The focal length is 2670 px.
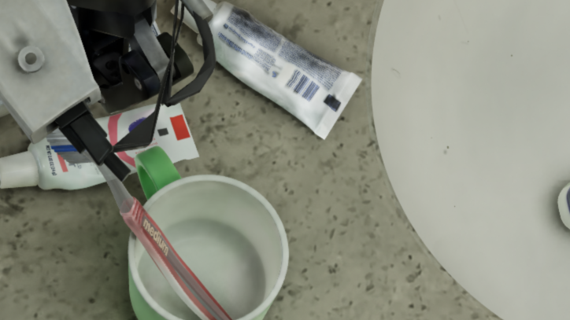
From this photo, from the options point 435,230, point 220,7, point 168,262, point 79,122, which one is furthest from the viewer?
point 435,230

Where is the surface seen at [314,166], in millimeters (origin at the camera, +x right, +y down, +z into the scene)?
(15, 3, 1370)

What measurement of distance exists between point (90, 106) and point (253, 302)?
0.132m

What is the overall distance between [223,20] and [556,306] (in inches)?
10.76

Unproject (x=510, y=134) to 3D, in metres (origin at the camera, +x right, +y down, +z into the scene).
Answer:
(0.128, -0.014, 1.510)

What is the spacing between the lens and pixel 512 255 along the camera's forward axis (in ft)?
4.899

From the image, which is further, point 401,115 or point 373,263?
point 401,115

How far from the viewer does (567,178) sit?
1515 mm

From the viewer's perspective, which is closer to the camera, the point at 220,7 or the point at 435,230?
the point at 220,7

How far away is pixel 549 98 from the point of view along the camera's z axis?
1.520 meters

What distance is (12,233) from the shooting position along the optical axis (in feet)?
4.422

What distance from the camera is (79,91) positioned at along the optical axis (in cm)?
112.5

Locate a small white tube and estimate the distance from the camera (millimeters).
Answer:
(308, 78), 1371 millimeters

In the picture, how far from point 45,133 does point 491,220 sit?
0.420 metres

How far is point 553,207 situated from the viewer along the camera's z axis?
151.0 cm

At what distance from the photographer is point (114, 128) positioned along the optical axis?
1.357 metres

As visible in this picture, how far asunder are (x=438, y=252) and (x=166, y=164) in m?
0.222

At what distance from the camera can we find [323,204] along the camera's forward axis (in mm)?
1365
